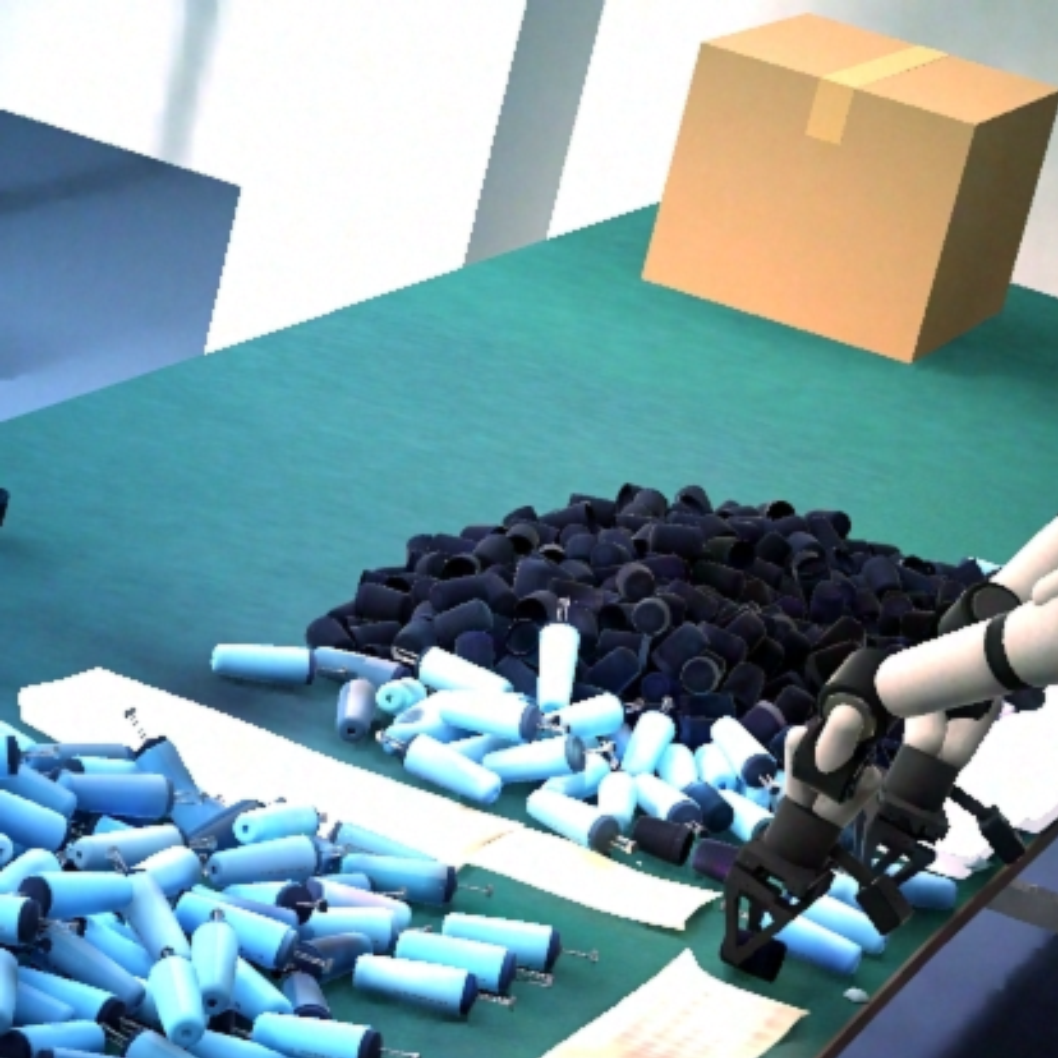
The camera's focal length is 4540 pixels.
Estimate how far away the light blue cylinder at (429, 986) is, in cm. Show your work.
Actual size ≈ 12.9 cm
Endpoints: (352, 974), (515, 1001)
Apparent size = √((515 − 352)² + (1001 − 974)²) = 165 px
Distance = focal length × actual size / apparent size = 4540 × 12.9 / 165 = 354.9 cm
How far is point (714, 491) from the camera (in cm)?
528.0
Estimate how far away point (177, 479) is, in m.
4.78
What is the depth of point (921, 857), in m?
3.94
